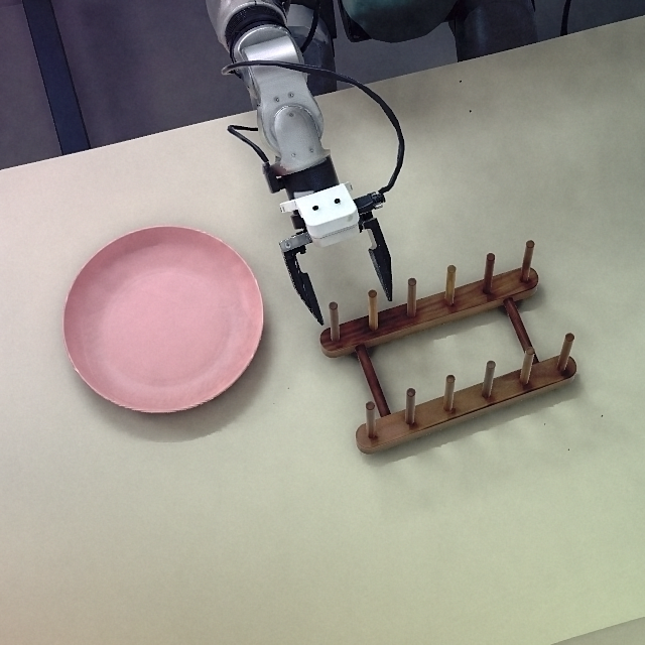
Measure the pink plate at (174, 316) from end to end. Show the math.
Actual size: about 19.1 cm
Edges: (62, 319), (263, 319)
Size in the image = 263 - 62 = 201 px
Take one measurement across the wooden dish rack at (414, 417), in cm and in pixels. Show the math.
Actual size: about 12.5 cm
Edges: (430, 295), (474, 417)
Size in the image = sqrt((474 - 430)^2 + (417 - 295)^2) = 130 px
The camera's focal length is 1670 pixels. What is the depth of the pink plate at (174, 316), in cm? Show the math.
Depth = focal length * actual size / size in the image = 1670 * 19.1 / 201 = 158.7 cm
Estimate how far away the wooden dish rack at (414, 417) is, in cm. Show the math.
Depth = focal length * actual size / size in the image = 1670 * 12.5 / 130 = 160.6 cm
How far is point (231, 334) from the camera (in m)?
1.589
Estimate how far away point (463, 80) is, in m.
1.690
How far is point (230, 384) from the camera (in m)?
1.544
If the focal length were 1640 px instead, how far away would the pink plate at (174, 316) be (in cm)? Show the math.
Depth = focal length * actual size / size in the image = 1640 * 19.1 / 201 = 155.8 cm
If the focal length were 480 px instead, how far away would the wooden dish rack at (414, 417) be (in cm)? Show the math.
Depth = focal length * actual size / size in the image = 480 * 12.5 / 130 = 46.2 cm
